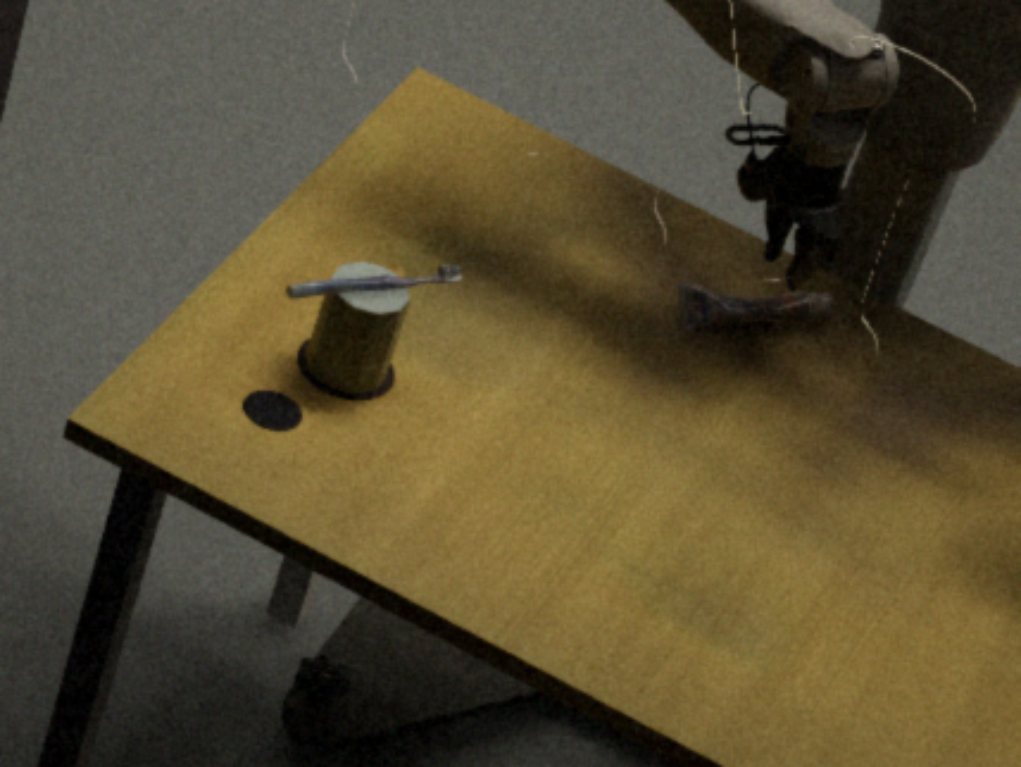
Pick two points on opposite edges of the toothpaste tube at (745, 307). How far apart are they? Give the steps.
Real span ≈ 14.2 cm
Opposite edges: (681, 307), (810, 307)
Span in pixels = 810 - 681 = 129 px
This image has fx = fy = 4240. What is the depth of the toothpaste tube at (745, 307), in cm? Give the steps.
Depth = focal length * real span / span in pixels = 4240 * 14.2 / 129 = 466.7 cm
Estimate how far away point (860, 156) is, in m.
4.547
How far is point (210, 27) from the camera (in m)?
5.973
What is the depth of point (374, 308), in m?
4.157
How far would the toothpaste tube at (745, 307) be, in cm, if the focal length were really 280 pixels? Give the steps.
Depth = focal length * real span / span in pixels = 280 * 14.2 / 129 = 30.8 cm
